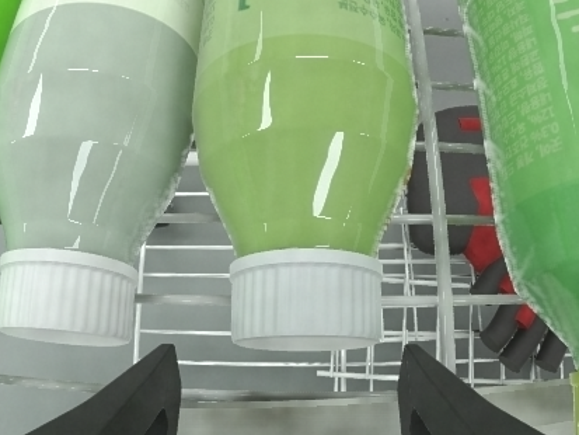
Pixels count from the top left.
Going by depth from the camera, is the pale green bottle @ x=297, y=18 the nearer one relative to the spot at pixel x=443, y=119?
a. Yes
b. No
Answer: a
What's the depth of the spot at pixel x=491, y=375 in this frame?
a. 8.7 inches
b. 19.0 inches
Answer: b
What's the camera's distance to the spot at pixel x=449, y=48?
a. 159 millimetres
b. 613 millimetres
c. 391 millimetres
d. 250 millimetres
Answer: b
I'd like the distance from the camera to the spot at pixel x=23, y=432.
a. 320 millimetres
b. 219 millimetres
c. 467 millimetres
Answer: c
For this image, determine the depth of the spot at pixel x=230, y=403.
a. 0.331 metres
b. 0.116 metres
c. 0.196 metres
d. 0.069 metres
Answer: b
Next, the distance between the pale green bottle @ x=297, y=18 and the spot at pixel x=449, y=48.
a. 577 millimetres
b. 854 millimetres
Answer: a
